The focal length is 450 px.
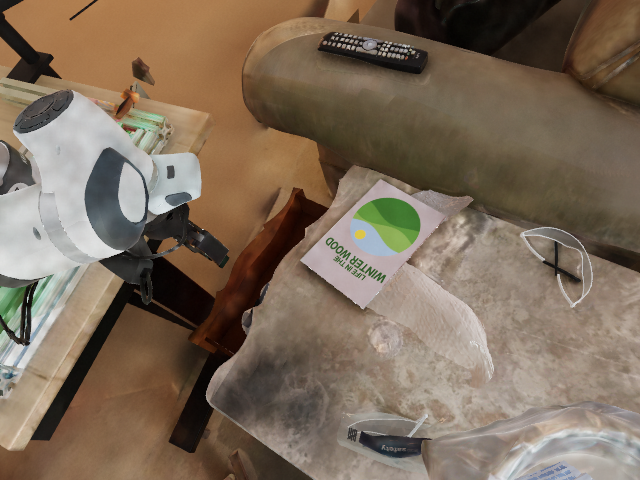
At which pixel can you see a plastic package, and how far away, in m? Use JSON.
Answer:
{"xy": [369, 430], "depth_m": 0.648}

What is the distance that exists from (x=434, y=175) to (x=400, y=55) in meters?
0.219

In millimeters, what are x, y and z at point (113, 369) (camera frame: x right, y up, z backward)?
(-647, -405, -1406)

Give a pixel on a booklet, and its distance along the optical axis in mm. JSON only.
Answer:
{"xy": [373, 242], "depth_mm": 809}

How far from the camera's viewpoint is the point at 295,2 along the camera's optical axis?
203.9 centimetres

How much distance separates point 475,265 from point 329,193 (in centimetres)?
82.9

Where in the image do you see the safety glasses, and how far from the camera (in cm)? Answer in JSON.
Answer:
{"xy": [566, 240], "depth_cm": 74.9}

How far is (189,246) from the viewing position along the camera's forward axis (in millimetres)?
668

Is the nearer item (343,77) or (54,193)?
(54,193)

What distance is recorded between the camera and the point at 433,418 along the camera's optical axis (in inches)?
27.03

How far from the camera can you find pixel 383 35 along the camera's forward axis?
2.838 ft

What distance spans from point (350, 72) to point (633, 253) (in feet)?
2.524

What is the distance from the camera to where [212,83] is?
188.5 cm

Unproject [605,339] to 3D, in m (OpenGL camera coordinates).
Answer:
(0.440, -0.153, -0.692)

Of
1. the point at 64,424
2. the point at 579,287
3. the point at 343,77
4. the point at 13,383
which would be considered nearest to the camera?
the point at 13,383

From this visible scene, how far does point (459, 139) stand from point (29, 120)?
60.8 centimetres

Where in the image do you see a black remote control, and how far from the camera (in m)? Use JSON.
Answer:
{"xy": [331, 45], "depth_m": 0.835}

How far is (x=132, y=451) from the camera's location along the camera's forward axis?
128.7 centimetres

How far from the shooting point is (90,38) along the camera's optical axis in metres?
2.170

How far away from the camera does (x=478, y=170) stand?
29.37 inches

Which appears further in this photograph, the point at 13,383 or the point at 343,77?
the point at 343,77
